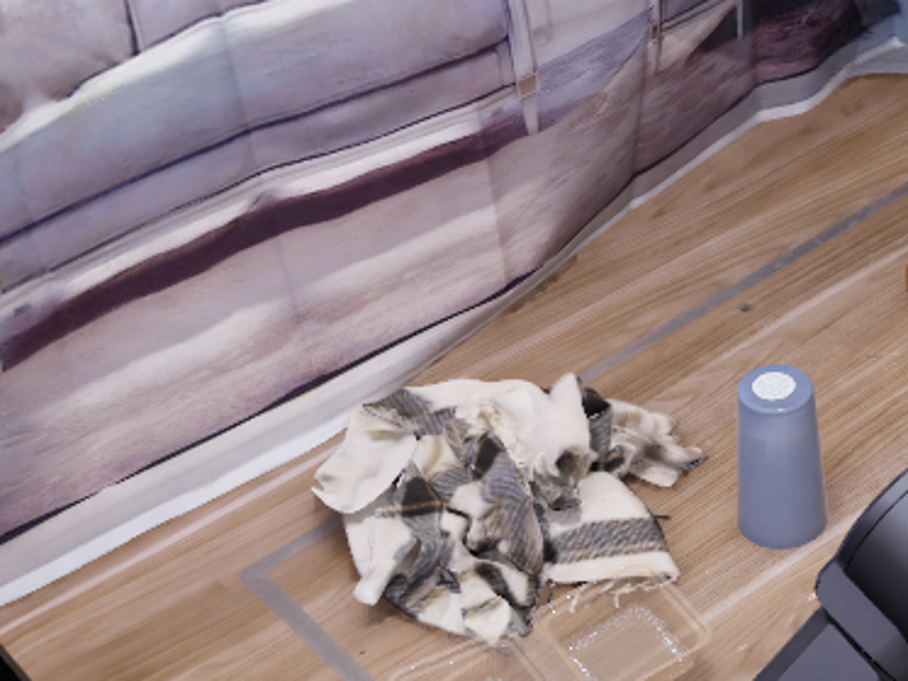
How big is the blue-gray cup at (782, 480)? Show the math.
Actual span: about 17.8 cm
Opposite edges: (782, 364), (782, 549)
Span in the image = 549 - 364 = 185 px
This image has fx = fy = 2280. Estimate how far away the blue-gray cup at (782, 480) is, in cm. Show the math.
Depth = focal length * actual span / span in the image = 2280 * 17.8 / 185 = 219.4 cm
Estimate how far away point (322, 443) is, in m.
2.331
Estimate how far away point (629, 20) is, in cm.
245.9
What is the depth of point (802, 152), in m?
2.760
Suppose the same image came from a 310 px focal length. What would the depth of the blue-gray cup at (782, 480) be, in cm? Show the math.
Depth = focal length * actual span / span in the image = 310 * 17.8 / 185 = 29.8 cm
